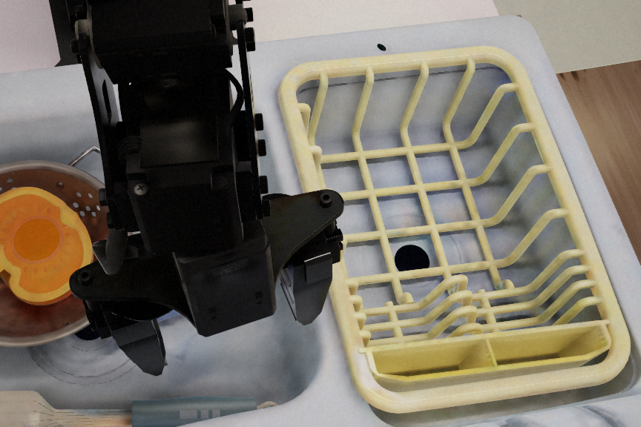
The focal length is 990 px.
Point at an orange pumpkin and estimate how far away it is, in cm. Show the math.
Location: (22, 243)
Opposite edges: (0, 277), (70, 208)
Span in pixels = sqrt((70 - 0)**2 + (277 - 208)**2) = 98 px
Actual span ~ 4.7 cm
Distance = focal length * actual span / span in pixels = 990 * 4.7 / 98 = 47.5 cm
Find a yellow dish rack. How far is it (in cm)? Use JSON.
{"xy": [466, 374], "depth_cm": 42.7}
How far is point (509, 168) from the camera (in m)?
0.547
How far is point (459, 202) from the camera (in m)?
0.541
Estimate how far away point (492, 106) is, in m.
0.522
